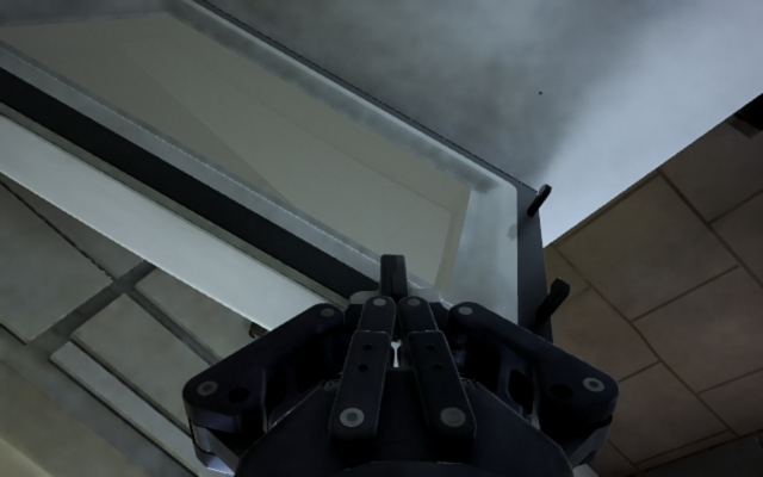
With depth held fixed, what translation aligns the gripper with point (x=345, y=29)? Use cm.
left: 4.1, then up: 9.2

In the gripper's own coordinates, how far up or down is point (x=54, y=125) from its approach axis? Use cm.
up: 6.2

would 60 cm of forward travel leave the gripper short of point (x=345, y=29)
no

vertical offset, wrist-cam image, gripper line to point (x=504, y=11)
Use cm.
up: 10.7

